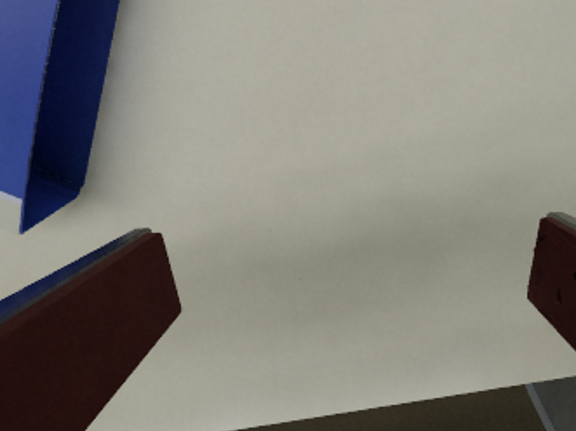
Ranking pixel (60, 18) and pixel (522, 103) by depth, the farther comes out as pixel (60, 18).
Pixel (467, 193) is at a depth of sixteen centimetres.
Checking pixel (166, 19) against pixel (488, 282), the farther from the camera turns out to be pixel (488, 282).
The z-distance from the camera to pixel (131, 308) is seven centimetres.
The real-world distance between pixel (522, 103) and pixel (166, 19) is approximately sixteen centimetres.
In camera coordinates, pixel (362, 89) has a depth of fifteen centimetres.
